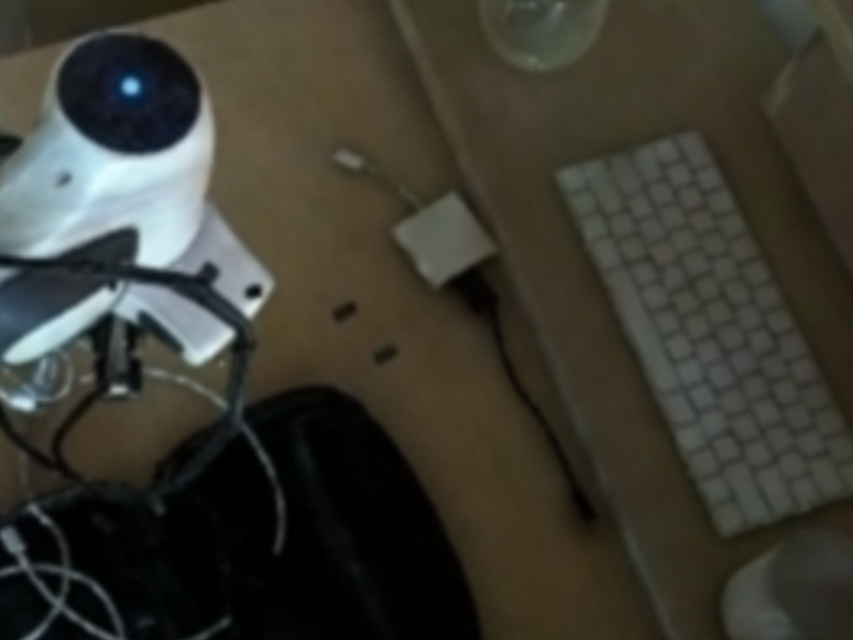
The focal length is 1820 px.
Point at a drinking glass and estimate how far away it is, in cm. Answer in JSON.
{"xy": [534, 21], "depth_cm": 126.0}
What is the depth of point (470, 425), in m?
1.234
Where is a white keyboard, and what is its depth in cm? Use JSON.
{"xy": [722, 302], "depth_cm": 125.9}
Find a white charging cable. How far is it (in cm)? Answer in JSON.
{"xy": [4, 528], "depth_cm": 115.5}
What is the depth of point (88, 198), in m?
0.846
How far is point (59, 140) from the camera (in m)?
0.842
